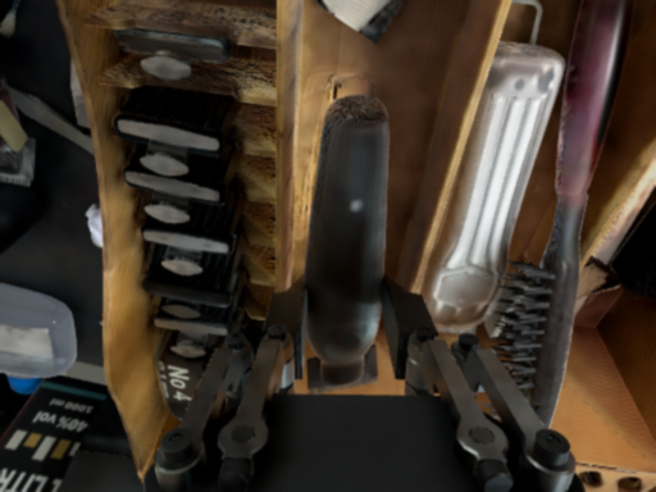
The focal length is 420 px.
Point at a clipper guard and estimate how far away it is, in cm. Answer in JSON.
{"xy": [176, 65], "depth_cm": 17.0}
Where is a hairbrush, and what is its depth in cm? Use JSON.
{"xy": [600, 59], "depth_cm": 17.2}
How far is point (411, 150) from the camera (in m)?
0.24
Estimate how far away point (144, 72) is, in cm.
18.6
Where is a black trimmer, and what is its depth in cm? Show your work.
Position in the image: (354, 264)
Opposite edges: (306, 242), (385, 247)
Apparent span = sqrt((385 - 306)^2 + (247 - 242)^2) = 79 px
Actual span: about 3.3 cm
Distance = focal length * actual span / apparent span = 420 * 3.3 / 79 = 17.5 cm
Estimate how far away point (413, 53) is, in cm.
20.5
